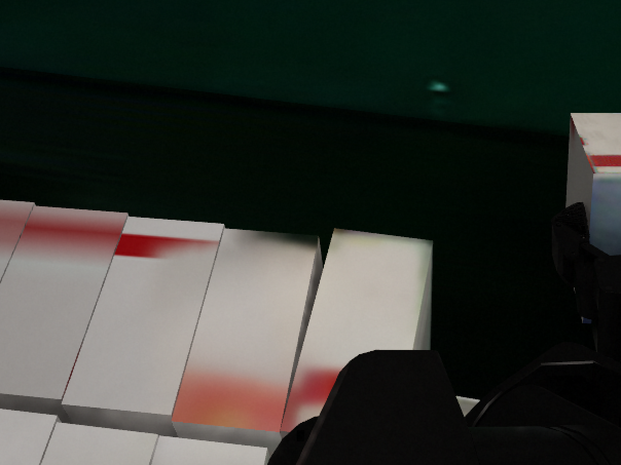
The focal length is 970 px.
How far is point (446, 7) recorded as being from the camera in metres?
1.106

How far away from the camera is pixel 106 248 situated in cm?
60.0

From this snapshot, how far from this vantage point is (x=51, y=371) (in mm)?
552

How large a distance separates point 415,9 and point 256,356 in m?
0.668

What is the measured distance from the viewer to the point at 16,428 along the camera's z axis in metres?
0.532

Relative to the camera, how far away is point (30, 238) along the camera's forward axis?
2.004 ft

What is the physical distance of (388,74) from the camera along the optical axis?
3.437 ft

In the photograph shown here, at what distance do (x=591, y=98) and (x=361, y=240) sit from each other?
1.684 ft

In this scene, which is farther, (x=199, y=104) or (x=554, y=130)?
(x=199, y=104)

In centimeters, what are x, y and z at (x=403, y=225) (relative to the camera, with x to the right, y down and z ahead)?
(8.9, -0.7, 93.2)

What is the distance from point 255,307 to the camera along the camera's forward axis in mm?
565

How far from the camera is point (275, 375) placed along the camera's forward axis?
1.760 feet

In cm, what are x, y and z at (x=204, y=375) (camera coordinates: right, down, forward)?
(-5.8, 7.8, 54.1)

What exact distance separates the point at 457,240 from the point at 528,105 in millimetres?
188

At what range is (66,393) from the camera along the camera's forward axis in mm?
542

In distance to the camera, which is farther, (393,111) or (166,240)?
(393,111)

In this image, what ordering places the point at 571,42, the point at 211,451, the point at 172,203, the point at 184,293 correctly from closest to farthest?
the point at 211,451 → the point at 184,293 → the point at 172,203 → the point at 571,42

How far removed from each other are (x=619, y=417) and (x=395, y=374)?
26.9 centimetres

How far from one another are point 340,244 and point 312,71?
1.676 ft

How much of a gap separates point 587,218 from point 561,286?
138 mm

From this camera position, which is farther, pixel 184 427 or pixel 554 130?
pixel 554 130

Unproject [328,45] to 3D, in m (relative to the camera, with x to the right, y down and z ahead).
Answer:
(0.020, -0.209, 1.083)

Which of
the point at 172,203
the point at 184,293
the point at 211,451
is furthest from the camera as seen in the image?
the point at 172,203
